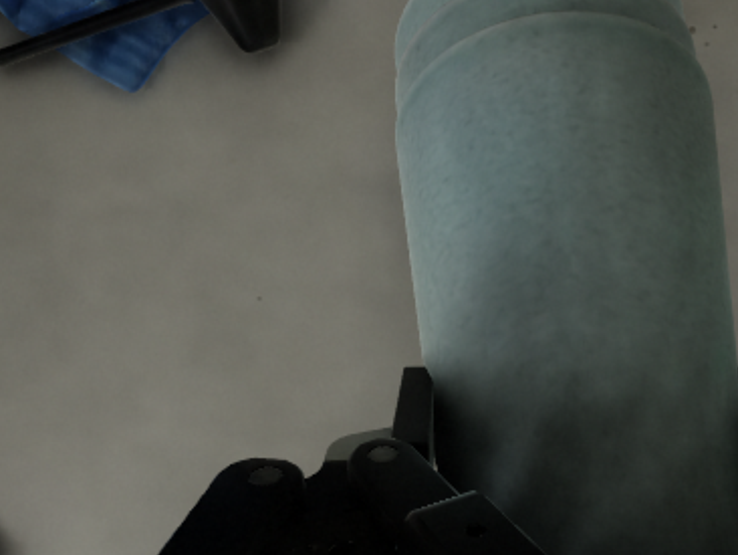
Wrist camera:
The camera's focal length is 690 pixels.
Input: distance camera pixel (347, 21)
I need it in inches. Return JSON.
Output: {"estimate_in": 10.5}
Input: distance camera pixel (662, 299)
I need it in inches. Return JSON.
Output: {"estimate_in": 5.0}
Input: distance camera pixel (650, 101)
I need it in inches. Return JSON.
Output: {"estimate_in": 5.8}
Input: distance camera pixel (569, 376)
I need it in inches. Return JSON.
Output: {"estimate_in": 4.8}
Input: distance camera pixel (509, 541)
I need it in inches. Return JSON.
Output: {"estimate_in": 3.4}
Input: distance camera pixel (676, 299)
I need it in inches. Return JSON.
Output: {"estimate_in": 5.1}
